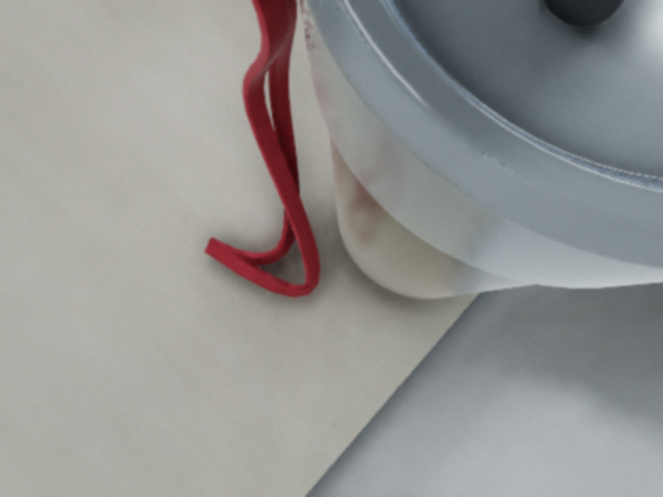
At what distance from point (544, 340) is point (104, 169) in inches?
7.26

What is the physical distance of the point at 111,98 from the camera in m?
0.194

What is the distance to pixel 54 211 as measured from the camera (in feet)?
0.608

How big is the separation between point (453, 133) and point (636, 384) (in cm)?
6.0

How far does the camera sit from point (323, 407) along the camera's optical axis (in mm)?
169

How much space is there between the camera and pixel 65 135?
191 millimetres

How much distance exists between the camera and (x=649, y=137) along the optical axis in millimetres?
41

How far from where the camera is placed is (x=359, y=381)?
17.1 centimetres

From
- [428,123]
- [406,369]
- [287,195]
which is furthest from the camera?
[406,369]

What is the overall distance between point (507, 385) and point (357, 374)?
0.074 meters

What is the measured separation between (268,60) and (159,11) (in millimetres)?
141

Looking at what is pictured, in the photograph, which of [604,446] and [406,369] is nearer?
[604,446]

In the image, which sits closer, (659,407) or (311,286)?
(659,407)

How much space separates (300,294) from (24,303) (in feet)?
0.381

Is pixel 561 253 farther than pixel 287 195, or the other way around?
pixel 287 195

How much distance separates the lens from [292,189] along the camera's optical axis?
0.152m

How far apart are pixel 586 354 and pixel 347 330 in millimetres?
99

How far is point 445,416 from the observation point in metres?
0.127

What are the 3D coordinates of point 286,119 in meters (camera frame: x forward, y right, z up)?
(0.145, -0.015, 0.044)

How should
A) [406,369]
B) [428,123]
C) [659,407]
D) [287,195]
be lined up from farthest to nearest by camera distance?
[406,369]
[287,195]
[659,407]
[428,123]

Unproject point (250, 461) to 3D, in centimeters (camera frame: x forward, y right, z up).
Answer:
(16.7, -3.2, -8.4)

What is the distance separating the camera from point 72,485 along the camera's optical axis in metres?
0.167

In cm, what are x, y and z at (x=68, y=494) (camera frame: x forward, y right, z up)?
(16.6, -10.2, -9.6)
